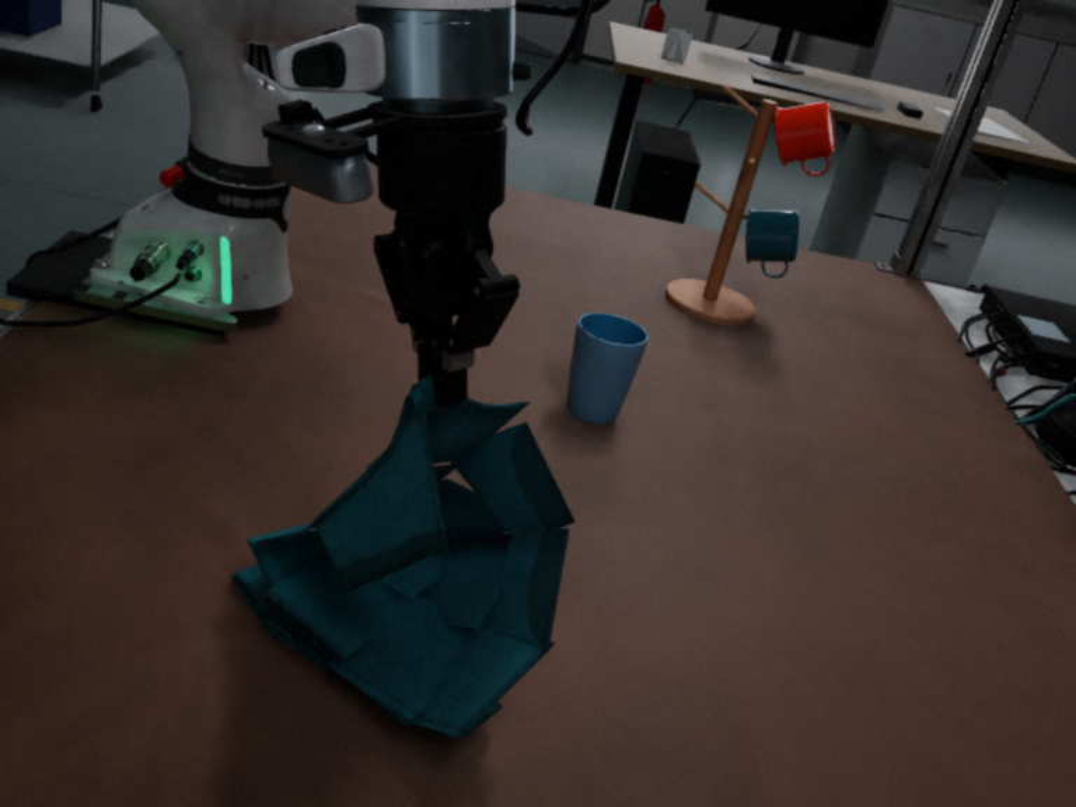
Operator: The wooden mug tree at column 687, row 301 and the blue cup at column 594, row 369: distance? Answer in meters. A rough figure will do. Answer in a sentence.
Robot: The blue cup at column 594, row 369 lies at a distance from the wooden mug tree at column 687, row 301 of about 0.4 m.
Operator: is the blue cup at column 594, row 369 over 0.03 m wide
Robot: Yes.
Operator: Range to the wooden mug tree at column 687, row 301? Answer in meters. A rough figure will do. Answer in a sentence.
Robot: From the lens, the wooden mug tree at column 687, row 301 is about 1.6 m away.
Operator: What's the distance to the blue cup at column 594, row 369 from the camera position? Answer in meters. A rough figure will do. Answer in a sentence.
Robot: The blue cup at column 594, row 369 is at a depth of 1.2 m.
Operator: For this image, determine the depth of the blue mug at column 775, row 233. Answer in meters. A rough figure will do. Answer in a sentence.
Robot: The depth of the blue mug at column 775, row 233 is 1.5 m.
